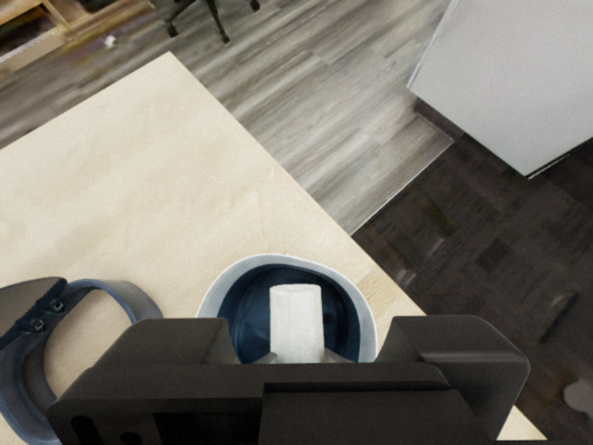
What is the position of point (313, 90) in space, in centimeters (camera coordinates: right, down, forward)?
(11.4, -86.6, 144.5)

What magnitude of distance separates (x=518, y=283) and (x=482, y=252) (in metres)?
0.202

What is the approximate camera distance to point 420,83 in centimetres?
122.1

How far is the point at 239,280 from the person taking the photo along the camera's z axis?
21.9 cm

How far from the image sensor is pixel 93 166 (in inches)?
12.63

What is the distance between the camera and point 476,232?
3.738 ft

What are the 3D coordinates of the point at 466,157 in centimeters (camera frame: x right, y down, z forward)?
(98.2, -37.2, 126.7)

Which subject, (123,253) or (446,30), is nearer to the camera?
(123,253)

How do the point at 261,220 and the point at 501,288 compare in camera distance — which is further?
the point at 501,288

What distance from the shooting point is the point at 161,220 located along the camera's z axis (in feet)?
0.961

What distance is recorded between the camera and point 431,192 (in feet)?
3.975

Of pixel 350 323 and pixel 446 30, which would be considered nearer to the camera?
pixel 350 323

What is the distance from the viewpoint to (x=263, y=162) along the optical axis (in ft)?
1.030

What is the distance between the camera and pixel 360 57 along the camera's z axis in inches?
59.73

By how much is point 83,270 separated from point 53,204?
11.2cm

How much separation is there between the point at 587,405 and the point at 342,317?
1.491 meters

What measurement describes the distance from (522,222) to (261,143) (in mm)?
1487

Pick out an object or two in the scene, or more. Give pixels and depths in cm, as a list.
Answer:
- light grey inner ring (368, 331): 16.5 cm
